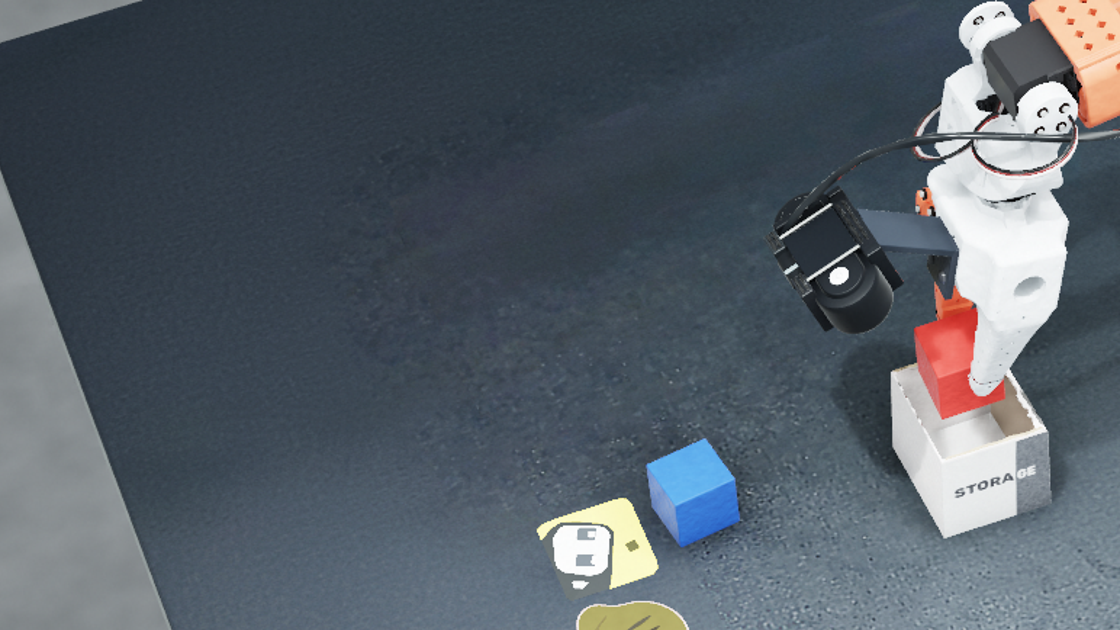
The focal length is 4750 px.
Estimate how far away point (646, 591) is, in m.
2.081
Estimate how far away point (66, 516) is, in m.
3.115
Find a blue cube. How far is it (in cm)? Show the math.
Position in the image: (707, 500)
Edges: (674, 451), (712, 533)
Apparent span = √((712 - 674)² + (533 - 451)²) = 90 px
Real span ≈ 4.0 cm
Distance = focal length × real span / apparent span = 4750 × 4.0 / 90 = 211.1 cm
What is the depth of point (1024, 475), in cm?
207.7
